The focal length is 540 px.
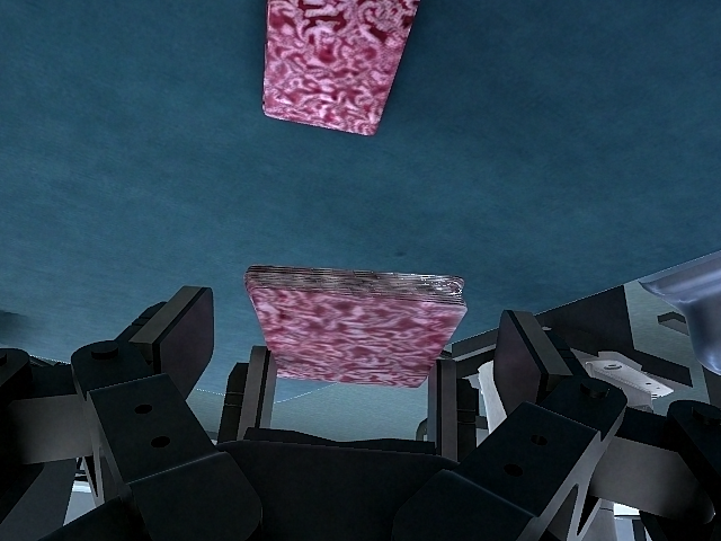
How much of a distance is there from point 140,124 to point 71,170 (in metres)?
0.078

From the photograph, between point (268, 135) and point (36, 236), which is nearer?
point (268, 135)

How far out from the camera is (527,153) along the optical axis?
0.302 m

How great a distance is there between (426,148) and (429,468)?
0.798ft

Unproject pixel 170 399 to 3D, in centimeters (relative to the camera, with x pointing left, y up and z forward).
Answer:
(2.9, -2.0, 8.4)

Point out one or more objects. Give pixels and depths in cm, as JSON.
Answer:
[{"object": "pink marbled block", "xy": [364, 327], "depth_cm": 16.0}]

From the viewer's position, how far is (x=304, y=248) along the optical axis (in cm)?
41.7

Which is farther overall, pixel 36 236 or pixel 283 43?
pixel 36 236

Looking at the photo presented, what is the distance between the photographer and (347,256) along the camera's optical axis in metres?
0.424

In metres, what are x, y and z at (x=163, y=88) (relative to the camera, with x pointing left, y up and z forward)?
(0.099, 0.092, 0.275)

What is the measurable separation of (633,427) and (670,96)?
0.214 m

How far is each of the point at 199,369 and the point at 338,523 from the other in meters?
0.082

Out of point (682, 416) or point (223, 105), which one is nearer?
point (682, 416)

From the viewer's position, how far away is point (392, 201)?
13.85 inches

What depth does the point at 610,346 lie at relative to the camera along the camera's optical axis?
21.60 inches

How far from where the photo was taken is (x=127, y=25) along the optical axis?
24.2 centimetres

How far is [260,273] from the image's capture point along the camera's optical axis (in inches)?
5.48

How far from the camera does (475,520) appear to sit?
6.1 cm
